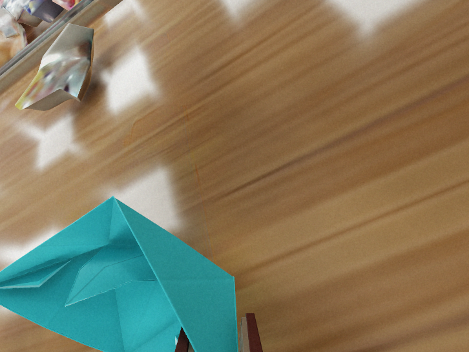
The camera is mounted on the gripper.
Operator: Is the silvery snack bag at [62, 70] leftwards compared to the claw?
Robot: Yes
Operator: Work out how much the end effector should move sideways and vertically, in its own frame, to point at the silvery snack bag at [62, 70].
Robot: 22.8 cm to the left, 14.9 cm up
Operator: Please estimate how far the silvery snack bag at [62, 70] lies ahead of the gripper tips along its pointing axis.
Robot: 30.5 cm
